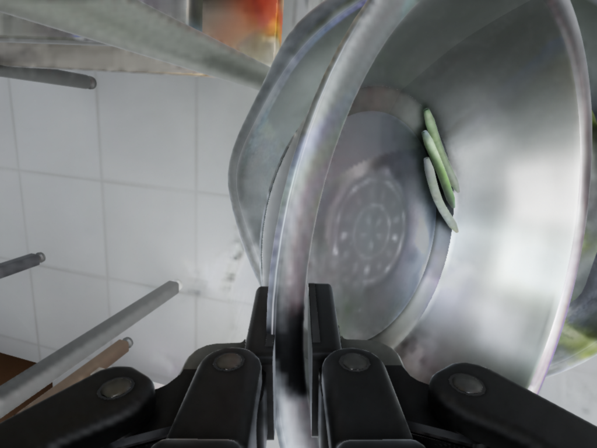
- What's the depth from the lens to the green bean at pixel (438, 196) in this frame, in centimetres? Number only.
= 23.7
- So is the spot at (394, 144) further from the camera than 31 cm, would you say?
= No
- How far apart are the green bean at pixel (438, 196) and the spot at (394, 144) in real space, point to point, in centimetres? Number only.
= 5.0
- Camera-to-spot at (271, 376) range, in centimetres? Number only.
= 7.8
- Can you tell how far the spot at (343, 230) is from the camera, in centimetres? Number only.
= 19.7
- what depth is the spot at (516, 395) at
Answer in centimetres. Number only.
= 6.1
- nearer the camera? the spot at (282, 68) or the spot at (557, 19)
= spot at (557, 19)
